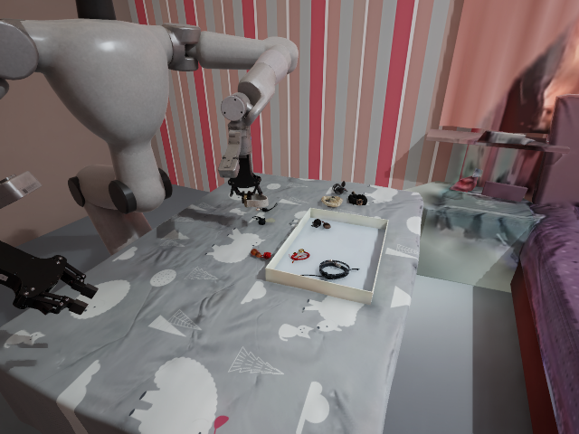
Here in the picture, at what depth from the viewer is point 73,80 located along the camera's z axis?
0.697 meters

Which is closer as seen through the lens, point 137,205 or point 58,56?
point 58,56

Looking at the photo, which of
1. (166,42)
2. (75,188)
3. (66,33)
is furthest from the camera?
(75,188)

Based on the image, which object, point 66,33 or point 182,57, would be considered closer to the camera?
point 66,33

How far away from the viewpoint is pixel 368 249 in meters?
0.836

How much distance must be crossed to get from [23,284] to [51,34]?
0.558 meters

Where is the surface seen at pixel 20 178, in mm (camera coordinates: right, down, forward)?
(-317, -45, 371)

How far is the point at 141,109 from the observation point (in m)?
0.802

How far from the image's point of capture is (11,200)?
0.363 m

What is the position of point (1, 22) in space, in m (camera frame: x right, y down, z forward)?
(-0.548, -0.371, 0.599)

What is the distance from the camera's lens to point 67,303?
1.445 ft

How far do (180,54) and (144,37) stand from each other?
5.26 inches

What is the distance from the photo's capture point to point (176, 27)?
86.3cm

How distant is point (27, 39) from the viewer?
634 mm

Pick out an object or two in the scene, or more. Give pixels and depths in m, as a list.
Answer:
- black braided bracelet (340,276): 0.726 m
- cream tray box (365,250): 0.832 m

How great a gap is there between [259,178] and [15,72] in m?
0.562

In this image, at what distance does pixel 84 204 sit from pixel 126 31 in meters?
0.654

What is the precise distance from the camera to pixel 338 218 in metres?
0.965
